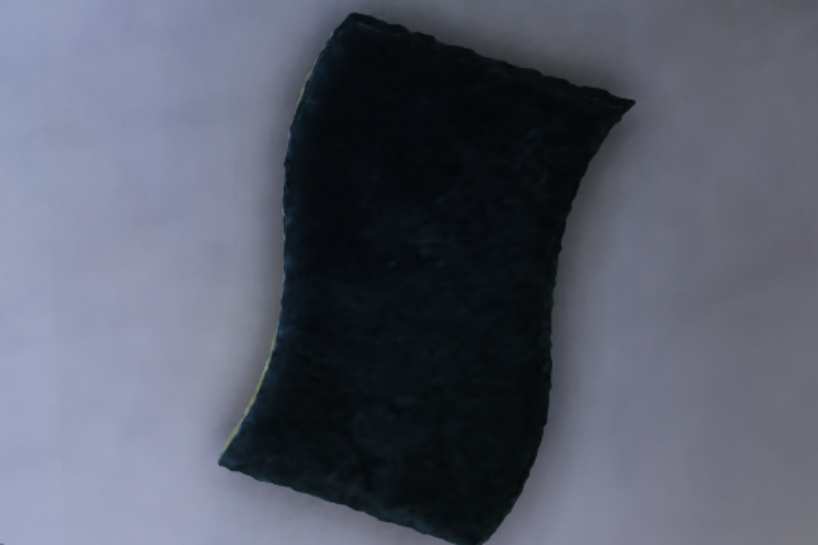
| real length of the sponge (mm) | 111 |
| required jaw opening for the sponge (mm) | 65 |
